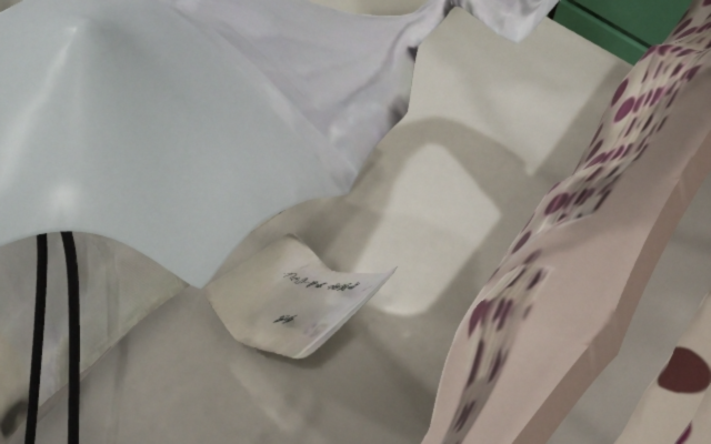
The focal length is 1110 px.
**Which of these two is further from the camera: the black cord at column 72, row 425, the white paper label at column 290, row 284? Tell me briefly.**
The white paper label, I'd say.

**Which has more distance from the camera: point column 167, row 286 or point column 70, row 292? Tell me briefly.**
Point column 167, row 286 sits farther back.

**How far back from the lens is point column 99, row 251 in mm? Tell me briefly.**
Depth: 372 mm.

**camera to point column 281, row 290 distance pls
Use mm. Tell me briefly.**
It's roughly 385 mm from the lens.

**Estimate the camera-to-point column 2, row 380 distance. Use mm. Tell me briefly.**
347 mm or so.

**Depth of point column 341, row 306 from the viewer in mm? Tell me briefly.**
Around 348 mm.

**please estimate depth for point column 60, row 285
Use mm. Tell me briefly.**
Looks like 360 mm.

